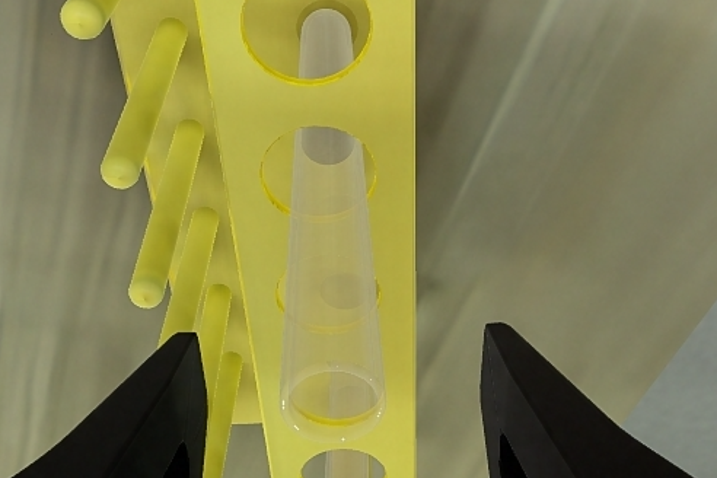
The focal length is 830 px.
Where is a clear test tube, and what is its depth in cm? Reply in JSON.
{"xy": [349, 334], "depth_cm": 10.7}
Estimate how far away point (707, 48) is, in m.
0.244
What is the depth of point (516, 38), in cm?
24.2
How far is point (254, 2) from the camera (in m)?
0.224
